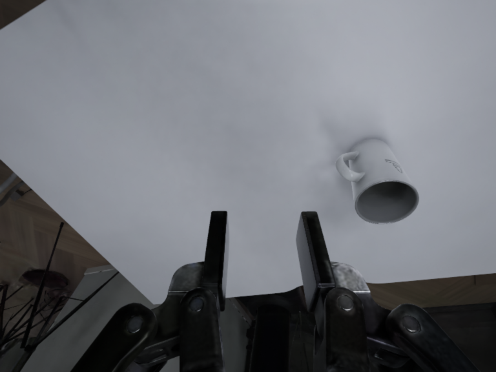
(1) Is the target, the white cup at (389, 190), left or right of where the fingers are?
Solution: Right
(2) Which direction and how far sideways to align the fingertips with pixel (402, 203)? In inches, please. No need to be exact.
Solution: Right 9 in
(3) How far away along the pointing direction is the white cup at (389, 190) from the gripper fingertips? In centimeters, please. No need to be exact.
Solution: Around 25 cm
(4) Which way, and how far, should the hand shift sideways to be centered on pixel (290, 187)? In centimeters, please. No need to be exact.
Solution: Right 8 cm
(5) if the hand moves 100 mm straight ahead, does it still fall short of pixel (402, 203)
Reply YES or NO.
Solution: YES
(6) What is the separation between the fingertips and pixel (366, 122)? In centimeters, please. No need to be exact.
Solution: Around 40 cm
